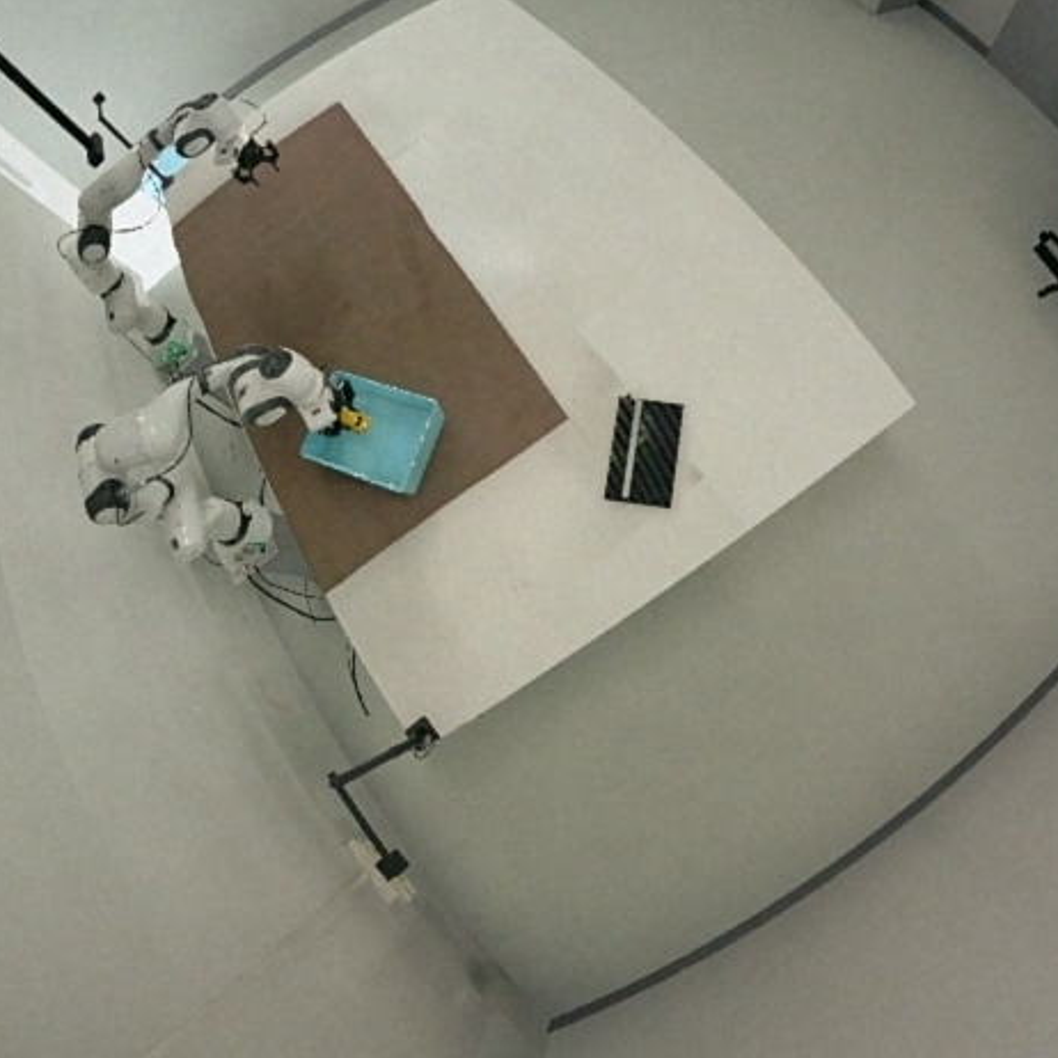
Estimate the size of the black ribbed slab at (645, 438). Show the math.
True span ≈ 25.7 cm
Edge pixels: (637, 503), (651, 401)
Span in pixels = √((651 - 637)² + (503 - 401)²) = 103 px
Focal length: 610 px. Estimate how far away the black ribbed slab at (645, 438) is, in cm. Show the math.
Depth = focal length × true span / span in pixels = 610 × 25.7 / 103 = 152.2 cm
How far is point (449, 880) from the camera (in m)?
2.034
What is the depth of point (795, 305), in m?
1.526
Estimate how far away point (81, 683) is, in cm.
111.2
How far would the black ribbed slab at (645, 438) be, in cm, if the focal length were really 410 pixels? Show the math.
Depth = focal length × true span / span in pixels = 410 × 25.7 / 103 = 102.3 cm
